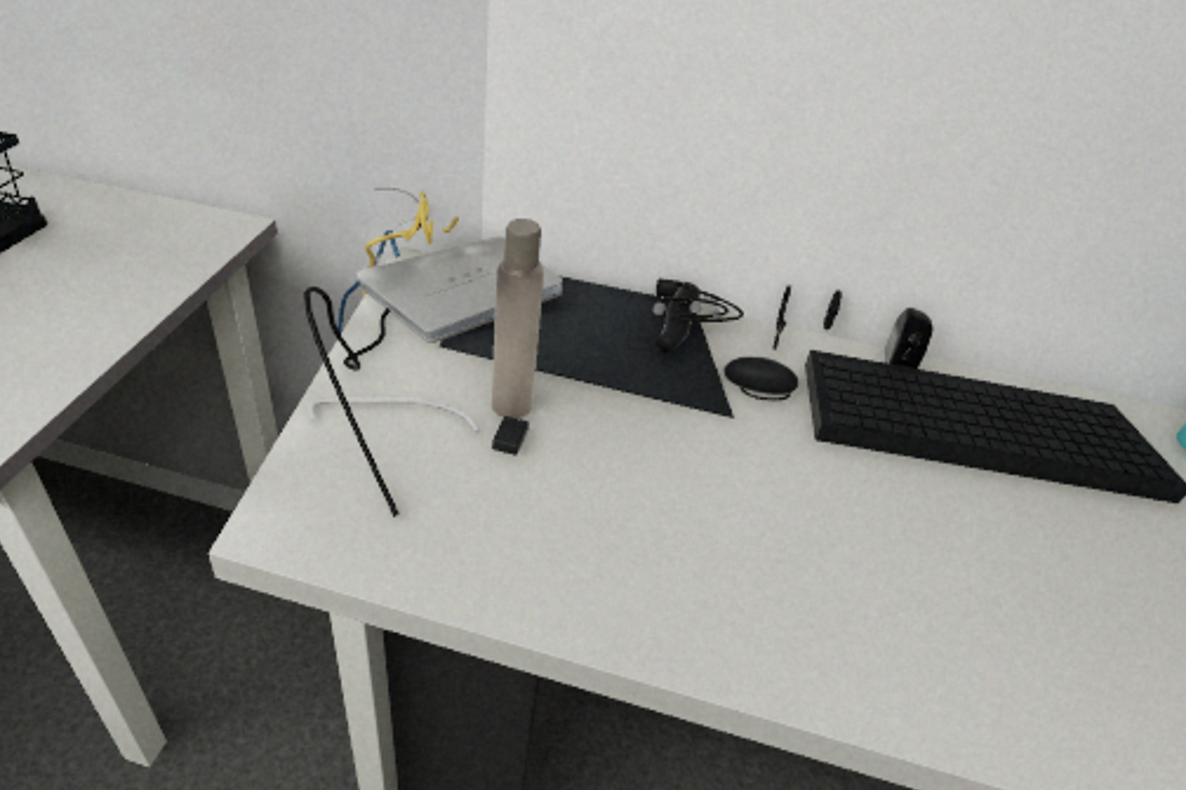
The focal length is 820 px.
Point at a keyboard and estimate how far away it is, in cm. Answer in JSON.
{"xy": [918, 424], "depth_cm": 92.3}
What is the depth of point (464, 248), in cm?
112.6
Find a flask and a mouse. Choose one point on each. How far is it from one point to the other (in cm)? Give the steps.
Flask: at (528, 273), depth ≈ 80.9 cm
Mouse: at (763, 372), depth ≈ 98.0 cm
Offset in the image plane ≈ 29.8 cm
Depth offset = 98.0 - 80.9 = 17.1 cm
Straight-line distance = sqrt(offset in the image plane^2 + depth offset^2) = sqrt(29.8^2 + 17.1^2) = 34.4 cm
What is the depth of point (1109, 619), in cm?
76.9
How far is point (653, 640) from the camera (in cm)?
72.7
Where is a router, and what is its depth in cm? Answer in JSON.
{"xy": [434, 299], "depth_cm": 105.5}
